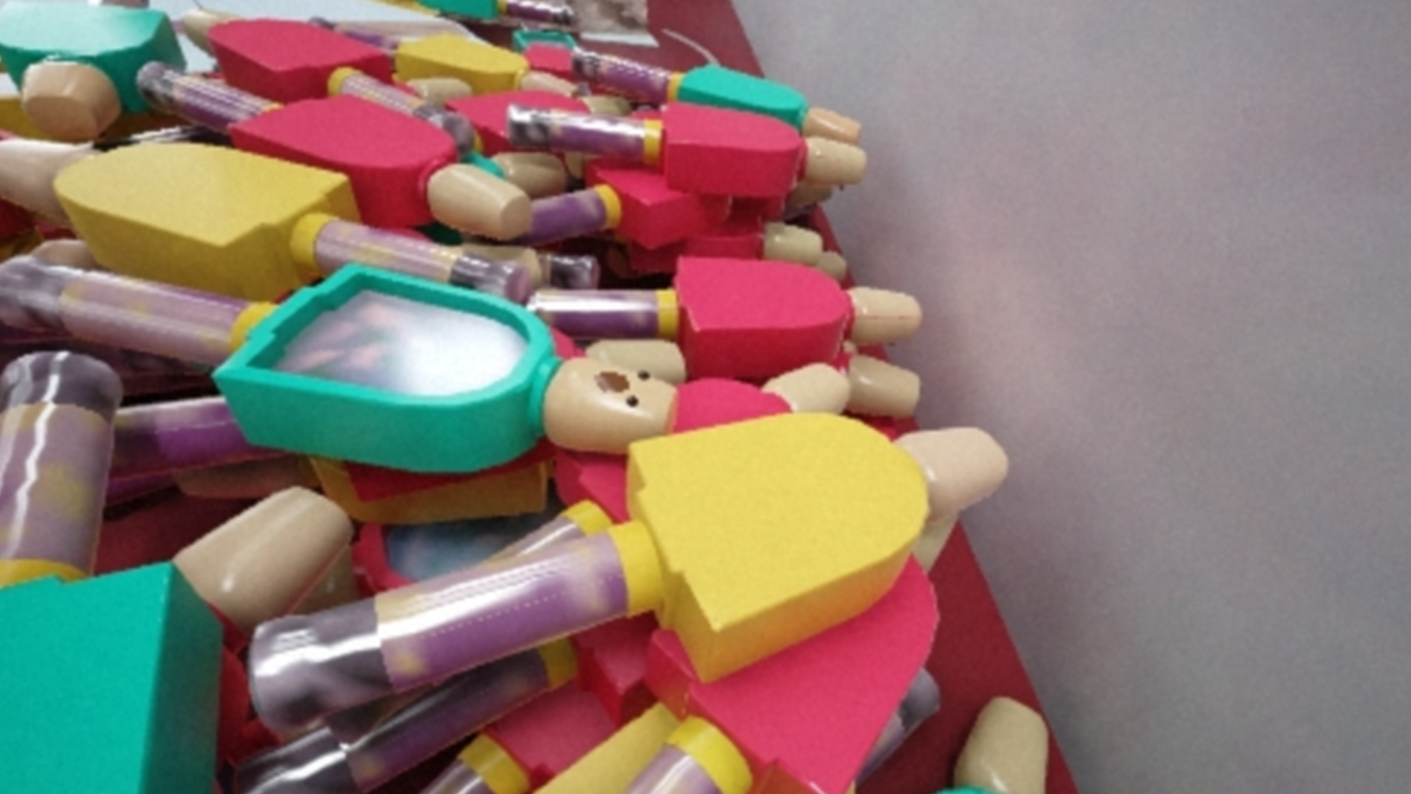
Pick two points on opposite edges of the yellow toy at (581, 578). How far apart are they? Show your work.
Actual size ≈ 16.7 cm
Edge pixels: (252, 641), (968, 505)
Size in the image = √((968 − 252)² + (641 − 505)²) = 729 px
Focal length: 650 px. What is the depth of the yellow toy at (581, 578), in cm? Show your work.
Distance from the camera = focal length × actual size ÷ size in the image = 650 × 16.7 ÷ 729 = 14.9 cm
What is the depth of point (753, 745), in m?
0.144
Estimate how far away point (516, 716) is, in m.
0.188
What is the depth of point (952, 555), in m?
0.295
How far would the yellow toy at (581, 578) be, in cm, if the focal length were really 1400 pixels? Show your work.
Distance from the camera = focal length × actual size ÷ size in the image = 1400 × 16.7 ÷ 729 = 32.1 cm
